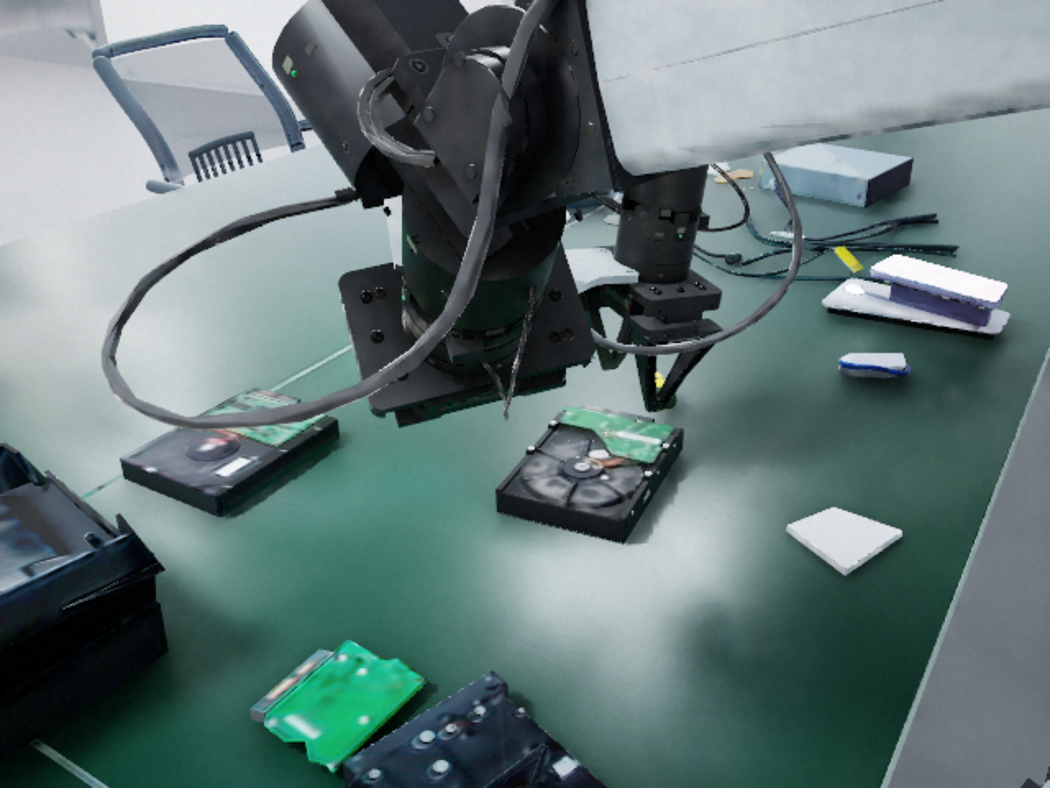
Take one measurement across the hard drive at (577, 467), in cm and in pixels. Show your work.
Real size ~ 10.5 cm
Opposite edges: (525, 455), (657, 487)
Apparent size = sqrt((657 - 525)**2 + (487 - 455)**2) = 136 px
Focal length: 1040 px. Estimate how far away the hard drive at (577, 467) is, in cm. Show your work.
Depth = focal length * real size / apparent size = 1040 * 10.5 / 136 = 80.3 cm
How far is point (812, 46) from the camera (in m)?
0.240
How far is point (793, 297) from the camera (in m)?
1.147
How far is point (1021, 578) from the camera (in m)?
1.904
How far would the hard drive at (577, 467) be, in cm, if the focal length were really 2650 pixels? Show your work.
Depth = focal length * real size / apparent size = 2650 * 10.5 / 136 = 204.6 cm
